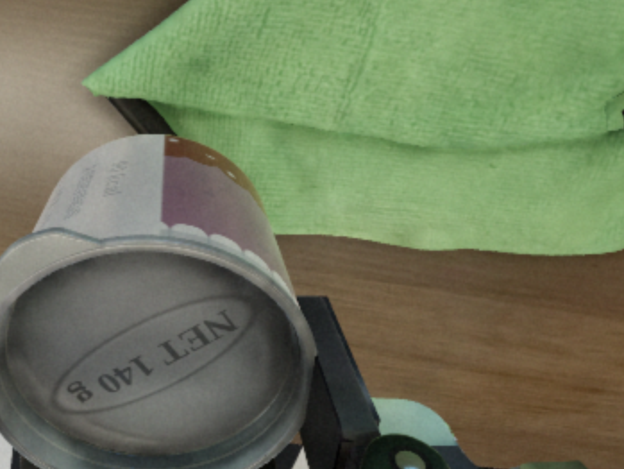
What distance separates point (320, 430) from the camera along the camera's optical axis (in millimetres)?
96

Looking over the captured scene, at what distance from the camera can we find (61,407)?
10.3cm

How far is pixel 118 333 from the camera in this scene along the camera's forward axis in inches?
3.81

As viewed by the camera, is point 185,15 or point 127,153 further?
point 185,15

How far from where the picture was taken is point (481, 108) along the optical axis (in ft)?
0.669

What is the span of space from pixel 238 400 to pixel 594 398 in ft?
0.815

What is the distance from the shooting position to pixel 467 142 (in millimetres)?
207

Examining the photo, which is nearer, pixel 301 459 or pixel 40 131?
pixel 40 131

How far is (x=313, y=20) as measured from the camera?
0.175 meters

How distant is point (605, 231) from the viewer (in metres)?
0.247

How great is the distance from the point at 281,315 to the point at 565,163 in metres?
0.162

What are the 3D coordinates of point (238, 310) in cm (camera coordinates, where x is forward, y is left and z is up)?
(10.1, 1.5, -1.5)

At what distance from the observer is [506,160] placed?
0.729 feet

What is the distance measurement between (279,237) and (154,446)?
117 mm

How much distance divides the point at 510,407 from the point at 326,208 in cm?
15.6

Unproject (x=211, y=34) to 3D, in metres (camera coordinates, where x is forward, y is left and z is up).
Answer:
(0.162, 0.033, 0.064)

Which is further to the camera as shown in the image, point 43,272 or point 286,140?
point 286,140
